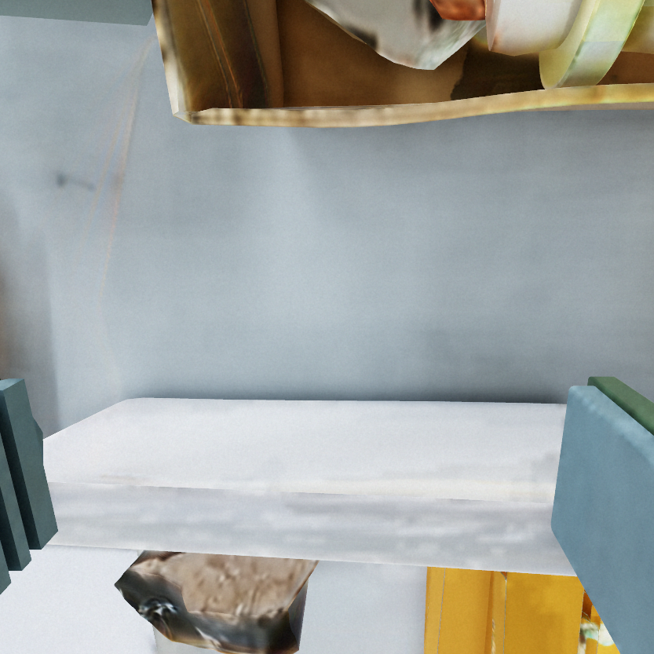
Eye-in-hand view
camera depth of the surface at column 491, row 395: 183 mm
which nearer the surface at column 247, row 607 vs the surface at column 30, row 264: The surface at column 247, row 607
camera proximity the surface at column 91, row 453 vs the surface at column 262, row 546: The surface at column 262, row 546
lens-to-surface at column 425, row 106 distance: 90 mm
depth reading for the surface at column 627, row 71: 143 mm
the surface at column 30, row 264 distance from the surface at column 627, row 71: 218 mm
